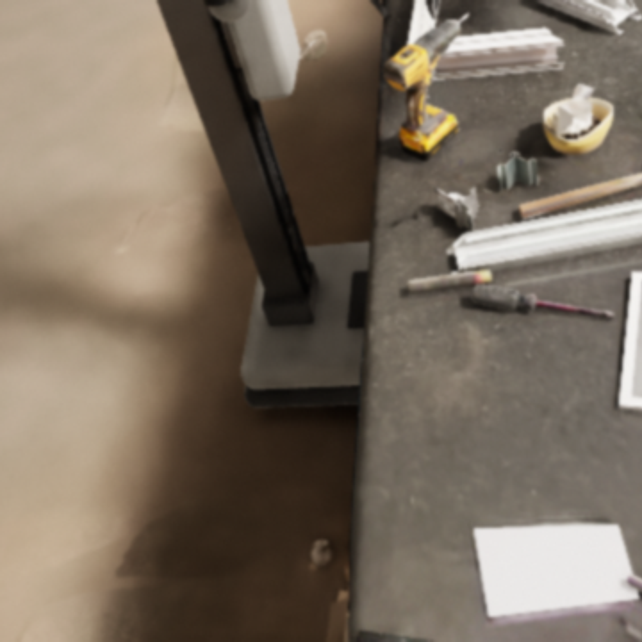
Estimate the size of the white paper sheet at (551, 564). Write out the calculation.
True span ≈ 18.8 cm
Endpoints: (481, 573), (627, 555)
Span in pixels = sqrt((627 - 481)^2 + (573 - 555)^2) = 147 px
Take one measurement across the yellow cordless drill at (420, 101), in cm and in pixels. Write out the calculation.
True span ≈ 23.5 cm
Endpoints: (415, 158), (427, 32)
Span in pixels = sqrt((427 - 415)^2 + (158 - 32)^2) = 127 px
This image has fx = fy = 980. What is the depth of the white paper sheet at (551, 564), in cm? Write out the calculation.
Depth = focal length * true span / span in pixels = 980 * 18.8 / 147 = 125.3 cm
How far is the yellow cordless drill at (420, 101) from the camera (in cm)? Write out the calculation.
Depth = focal length * true span / span in pixels = 980 * 23.5 / 127 = 181.3 cm
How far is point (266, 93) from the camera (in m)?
2.041
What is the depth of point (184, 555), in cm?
249.1
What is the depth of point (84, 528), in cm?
262.4
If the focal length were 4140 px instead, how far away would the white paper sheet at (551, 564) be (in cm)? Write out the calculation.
Depth = focal length * true span / span in pixels = 4140 * 18.8 / 147 = 529.5 cm
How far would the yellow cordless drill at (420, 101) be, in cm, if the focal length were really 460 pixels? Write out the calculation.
Depth = focal length * true span / span in pixels = 460 * 23.5 / 127 = 85.1 cm
